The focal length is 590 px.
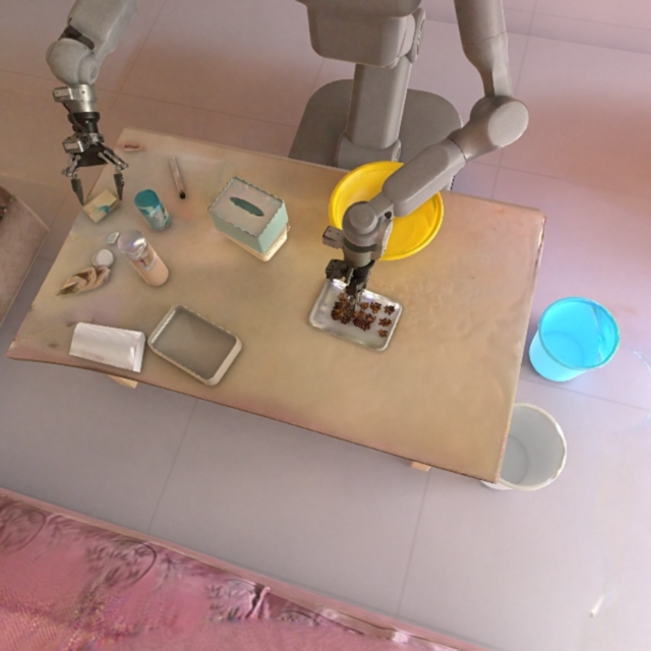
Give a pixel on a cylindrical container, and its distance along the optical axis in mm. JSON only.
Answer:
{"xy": [145, 269], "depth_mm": 1509}

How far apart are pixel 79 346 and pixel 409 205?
91.3 centimetres

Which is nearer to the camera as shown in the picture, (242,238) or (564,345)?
(242,238)

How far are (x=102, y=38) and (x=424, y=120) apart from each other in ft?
3.682

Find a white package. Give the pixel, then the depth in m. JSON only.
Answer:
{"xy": [107, 350], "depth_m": 1.505}

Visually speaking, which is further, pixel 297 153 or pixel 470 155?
pixel 297 153

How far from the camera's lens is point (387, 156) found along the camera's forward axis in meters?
1.888

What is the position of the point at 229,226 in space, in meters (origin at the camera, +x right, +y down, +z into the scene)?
(-0.245, -0.253, 1.494)

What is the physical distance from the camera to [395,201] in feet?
3.955

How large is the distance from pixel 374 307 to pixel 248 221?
391 millimetres

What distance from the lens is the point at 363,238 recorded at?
1223mm

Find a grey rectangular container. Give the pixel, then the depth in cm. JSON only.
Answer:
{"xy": [198, 335], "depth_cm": 154.0}

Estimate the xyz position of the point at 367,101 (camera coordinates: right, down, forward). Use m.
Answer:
(0.132, -0.704, 1.840)

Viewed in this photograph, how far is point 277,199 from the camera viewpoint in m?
1.498

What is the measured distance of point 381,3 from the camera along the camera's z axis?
118.4cm

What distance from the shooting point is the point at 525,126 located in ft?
3.949

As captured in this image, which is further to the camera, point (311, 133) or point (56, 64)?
point (311, 133)

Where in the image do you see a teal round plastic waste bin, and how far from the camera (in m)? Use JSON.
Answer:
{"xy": [578, 349], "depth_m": 1.978}

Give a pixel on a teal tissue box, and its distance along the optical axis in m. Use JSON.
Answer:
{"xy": [253, 240], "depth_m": 1.483}

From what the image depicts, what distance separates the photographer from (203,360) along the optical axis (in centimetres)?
151.3

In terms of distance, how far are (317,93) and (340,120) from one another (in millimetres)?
165

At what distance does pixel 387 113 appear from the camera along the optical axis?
1842 mm
